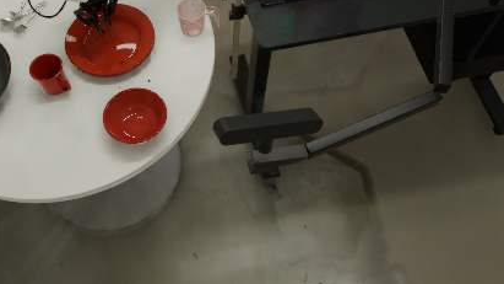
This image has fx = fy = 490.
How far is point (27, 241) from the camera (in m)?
1.952
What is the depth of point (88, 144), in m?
1.282
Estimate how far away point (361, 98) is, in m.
2.137
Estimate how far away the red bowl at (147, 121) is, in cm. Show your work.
Actual size ~ 16.3 cm
Edges: (103, 115), (166, 115)
Size in pixels = 166 - 103 = 63 px
Distance = focal length * actual size / size in pixels = 490 * 16.3 / 63 = 126.8 cm
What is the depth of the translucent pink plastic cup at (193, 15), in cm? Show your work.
Actual size ~ 10.7 cm
Edges: (179, 22), (214, 7)
Size in pixels = sqrt((214 - 179)**2 + (22 - 7)**2) = 38 px
Distance = focal length * actual size / size in pixels = 490 * 10.7 / 38 = 138.0 cm
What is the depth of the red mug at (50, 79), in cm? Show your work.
Actual size ~ 11.4 cm
Edges: (41, 55), (56, 95)
Size in pixels = sqrt((56 - 41)**2 + (95 - 55)**2) = 43 px
Distance = focal length * actual size / size in pixels = 490 * 11.4 / 43 = 129.9 cm
